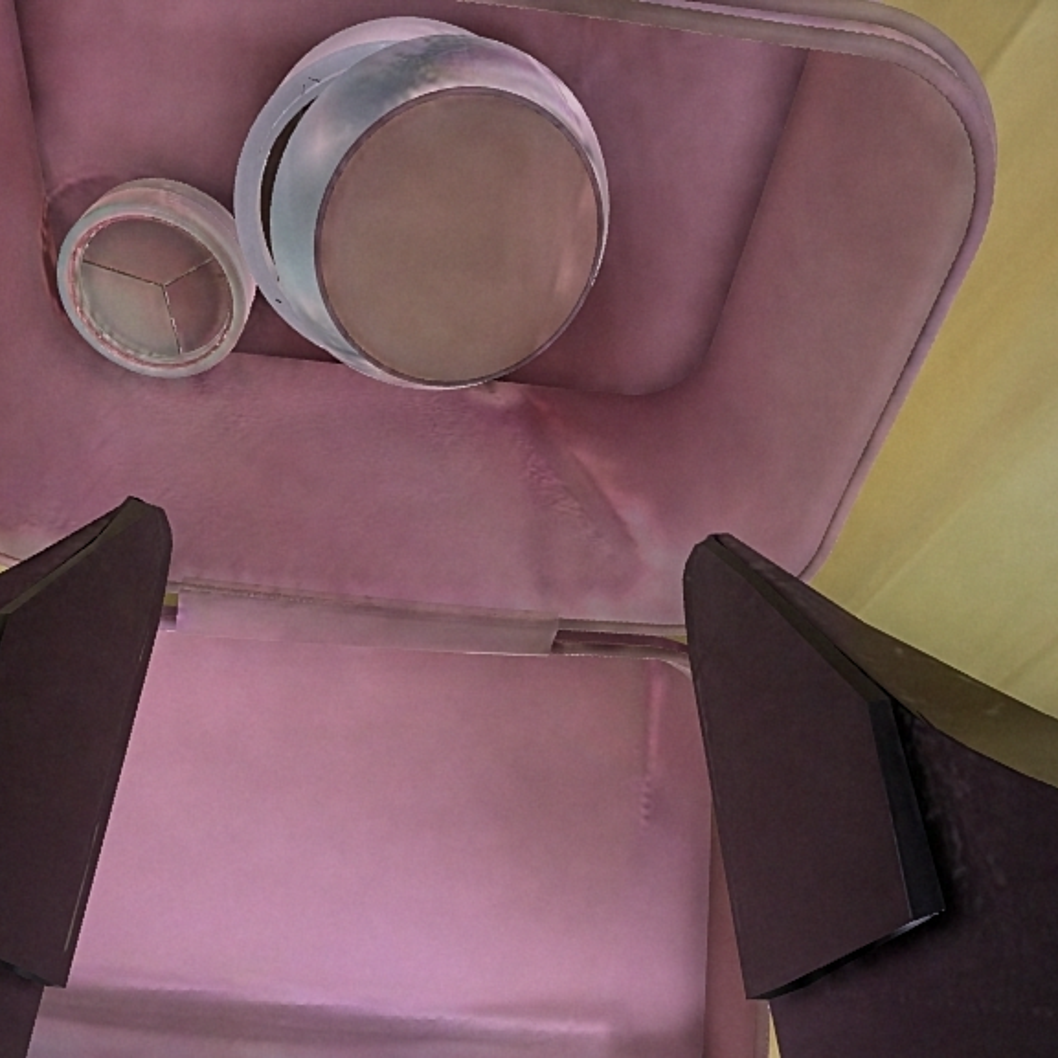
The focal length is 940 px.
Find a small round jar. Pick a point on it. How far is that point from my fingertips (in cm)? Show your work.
Where the fingertips would meet: pixel (425, 511), depth ~ 14.3 cm
Small round jar: pixel (173, 256), depth ~ 23.4 cm
Forward = object depth - fingertip depth = 23.4 - 14.3 = 9.1 cm
Right of the fingertips ~ -6.1 cm
Down from the fingertips ~ -6.5 cm
Straight-line distance = sqrt(forward**2 + right**2 + down**2) = sqrt(9.1**2 + (-6.1)**2 + (-6.5)**2) = 12.7 cm
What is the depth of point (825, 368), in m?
0.187
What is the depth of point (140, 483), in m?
0.223
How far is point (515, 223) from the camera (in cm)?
19.1
